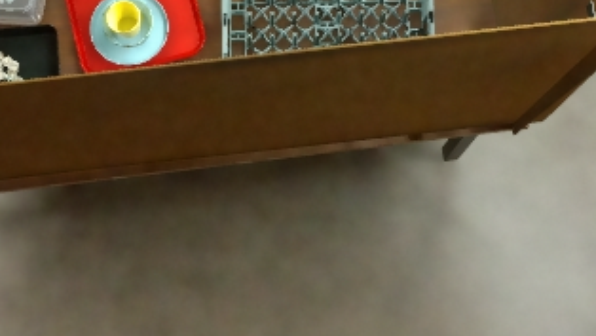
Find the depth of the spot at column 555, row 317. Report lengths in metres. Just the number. 3.37
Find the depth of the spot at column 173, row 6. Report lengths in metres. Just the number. 2.72
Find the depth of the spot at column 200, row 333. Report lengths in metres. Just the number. 3.35
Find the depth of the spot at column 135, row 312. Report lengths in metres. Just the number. 3.35
